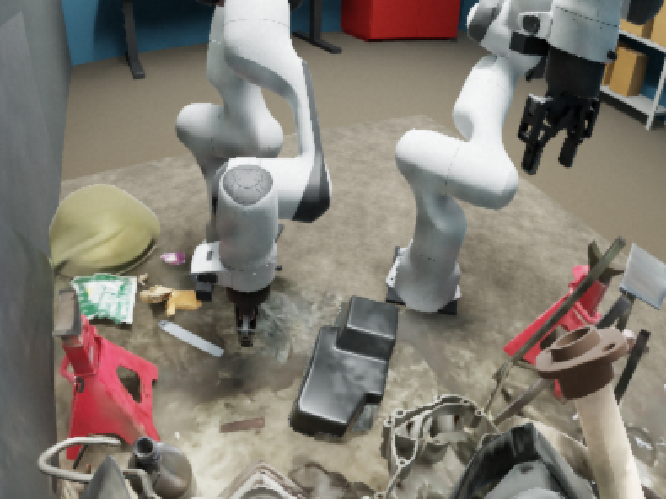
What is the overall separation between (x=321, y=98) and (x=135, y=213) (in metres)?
1.245

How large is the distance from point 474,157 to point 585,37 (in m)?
0.390

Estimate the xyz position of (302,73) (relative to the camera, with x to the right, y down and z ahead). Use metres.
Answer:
(-0.042, -0.268, 0.635)

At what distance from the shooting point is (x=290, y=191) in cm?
64.6

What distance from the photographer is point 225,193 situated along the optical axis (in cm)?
55.4

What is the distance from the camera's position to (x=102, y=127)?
1.690 metres

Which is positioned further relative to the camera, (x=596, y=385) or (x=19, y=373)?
(x=19, y=373)

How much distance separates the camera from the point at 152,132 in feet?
5.441

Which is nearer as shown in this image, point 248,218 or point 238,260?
point 248,218

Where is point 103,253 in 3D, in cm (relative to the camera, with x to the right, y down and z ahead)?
(-55.9, 1.5, 98.1)

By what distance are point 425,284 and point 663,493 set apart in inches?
27.96

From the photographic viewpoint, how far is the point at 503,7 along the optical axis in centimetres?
76.6

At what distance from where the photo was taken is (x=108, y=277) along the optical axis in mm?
961

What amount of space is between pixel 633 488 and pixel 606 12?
44.7 cm

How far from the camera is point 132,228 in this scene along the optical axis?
1.040 metres

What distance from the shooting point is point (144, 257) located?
105.7 cm

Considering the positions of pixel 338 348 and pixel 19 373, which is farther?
pixel 338 348
